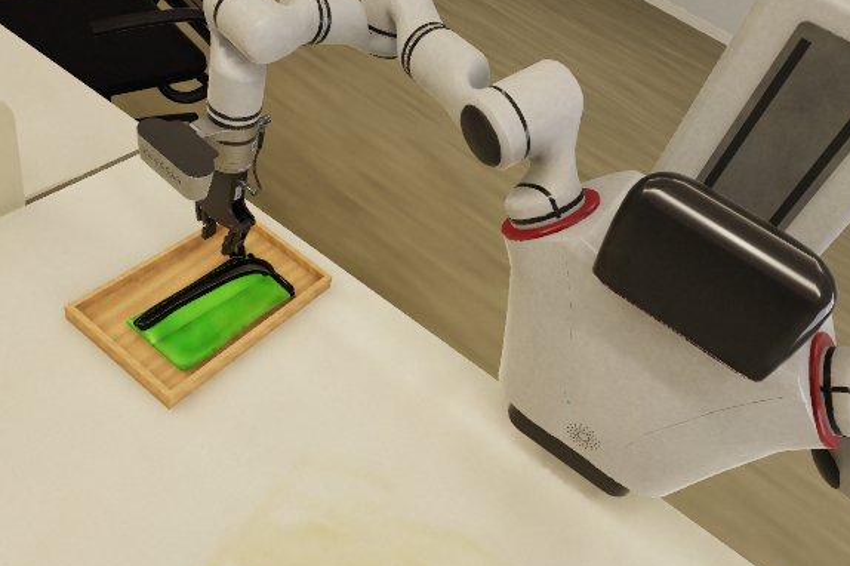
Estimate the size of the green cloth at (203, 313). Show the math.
Actual size ≈ 19.8 cm
Edge pixels: (154, 347), (273, 268)
Size in pixels = √((273 − 154)² + (347 − 268)²) = 143 px
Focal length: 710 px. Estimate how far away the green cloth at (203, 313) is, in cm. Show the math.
Depth = focal length × actual size ÷ size in pixels = 710 × 19.8 ÷ 143 = 98.3 cm
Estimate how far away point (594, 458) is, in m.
0.79
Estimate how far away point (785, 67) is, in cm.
65.7
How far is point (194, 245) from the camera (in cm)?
103.4
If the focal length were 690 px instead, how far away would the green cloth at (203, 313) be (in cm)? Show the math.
Depth = focal length × actual size ÷ size in pixels = 690 × 19.8 ÷ 143 = 95.5 cm
